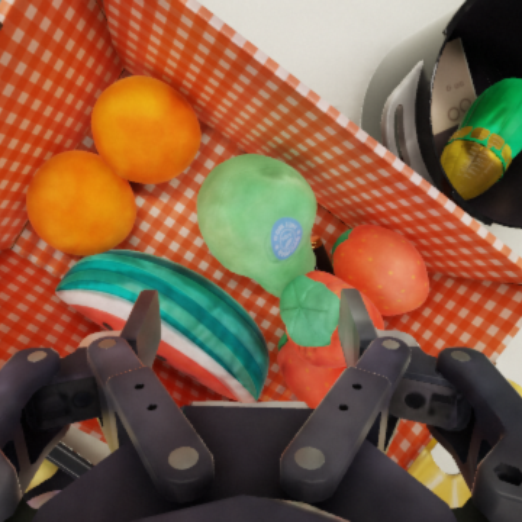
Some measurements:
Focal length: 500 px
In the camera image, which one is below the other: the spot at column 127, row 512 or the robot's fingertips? In the camera image, the spot at column 127, row 512 is below the robot's fingertips.
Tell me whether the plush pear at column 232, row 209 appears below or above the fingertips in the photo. The plush pear at column 232, row 209 appears above the fingertips in the photo.
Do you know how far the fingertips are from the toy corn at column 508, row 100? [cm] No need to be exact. Close to 19 cm.
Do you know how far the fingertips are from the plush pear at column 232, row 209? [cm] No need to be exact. Close to 6 cm.
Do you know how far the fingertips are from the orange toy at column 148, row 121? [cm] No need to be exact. Close to 11 cm.
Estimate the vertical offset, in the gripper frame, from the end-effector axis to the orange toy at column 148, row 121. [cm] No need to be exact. Move the gripper 6 cm up.
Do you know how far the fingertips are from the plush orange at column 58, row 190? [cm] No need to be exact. Close to 12 cm.
